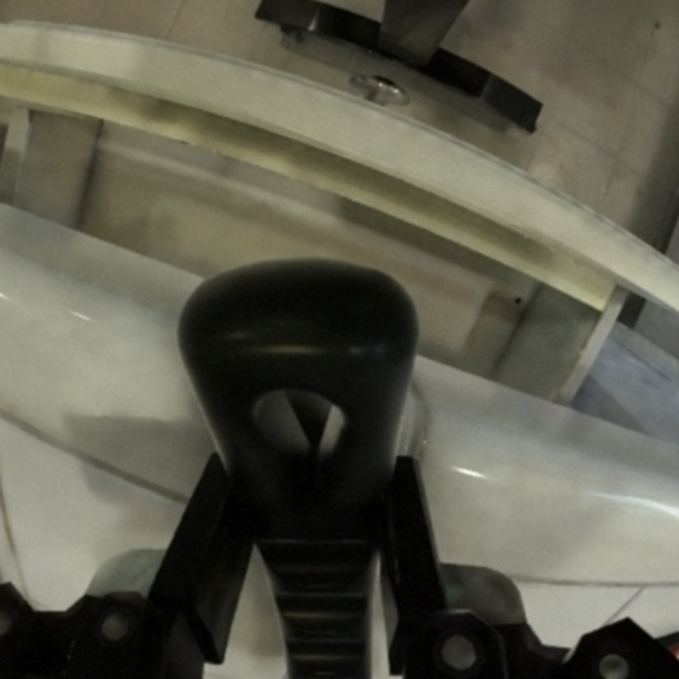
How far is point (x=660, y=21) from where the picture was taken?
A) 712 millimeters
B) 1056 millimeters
A) 712 millimeters
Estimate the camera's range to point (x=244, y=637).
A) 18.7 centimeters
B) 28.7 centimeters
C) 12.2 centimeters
C) 12.2 centimeters
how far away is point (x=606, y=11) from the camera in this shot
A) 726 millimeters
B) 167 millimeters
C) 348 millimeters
A) 726 millimeters
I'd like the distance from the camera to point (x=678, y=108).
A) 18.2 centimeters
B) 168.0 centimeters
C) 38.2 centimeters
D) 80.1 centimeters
D) 80.1 centimeters
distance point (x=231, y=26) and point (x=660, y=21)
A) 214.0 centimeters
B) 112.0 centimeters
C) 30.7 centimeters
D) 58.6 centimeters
B) 112.0 centimeters
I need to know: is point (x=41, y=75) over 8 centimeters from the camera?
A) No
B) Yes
B) Yes
